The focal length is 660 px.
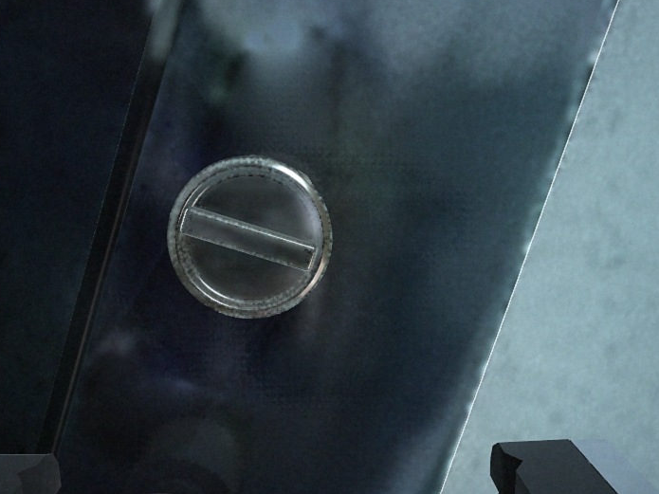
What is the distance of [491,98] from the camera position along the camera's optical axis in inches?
8.06

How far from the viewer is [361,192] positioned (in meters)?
0.208

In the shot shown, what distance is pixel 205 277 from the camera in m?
0.166

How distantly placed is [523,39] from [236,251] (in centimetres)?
11.2

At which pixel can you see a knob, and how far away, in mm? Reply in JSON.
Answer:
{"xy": [241, 220], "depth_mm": 164}

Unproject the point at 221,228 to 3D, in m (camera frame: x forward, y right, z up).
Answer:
(0.160, -0.026, 0.004)

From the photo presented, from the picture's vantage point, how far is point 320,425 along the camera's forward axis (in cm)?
22.0

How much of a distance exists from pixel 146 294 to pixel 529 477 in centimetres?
15.8

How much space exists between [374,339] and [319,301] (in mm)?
22

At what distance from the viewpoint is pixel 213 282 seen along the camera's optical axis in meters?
0.166

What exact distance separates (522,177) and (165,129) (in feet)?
0.373

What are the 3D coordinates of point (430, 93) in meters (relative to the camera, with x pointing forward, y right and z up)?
(0.204, 0.031, 0.048)

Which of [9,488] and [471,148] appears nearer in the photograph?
[9,488]

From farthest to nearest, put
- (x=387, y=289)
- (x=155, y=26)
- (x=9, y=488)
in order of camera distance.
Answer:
(x=387, y=289)
(x=155, y=26)
(x=9, y=488)

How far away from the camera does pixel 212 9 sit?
7.80 inches

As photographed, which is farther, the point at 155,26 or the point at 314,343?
the point at 314,343

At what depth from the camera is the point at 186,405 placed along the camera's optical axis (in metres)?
0.217

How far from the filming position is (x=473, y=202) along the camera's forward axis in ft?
0.688
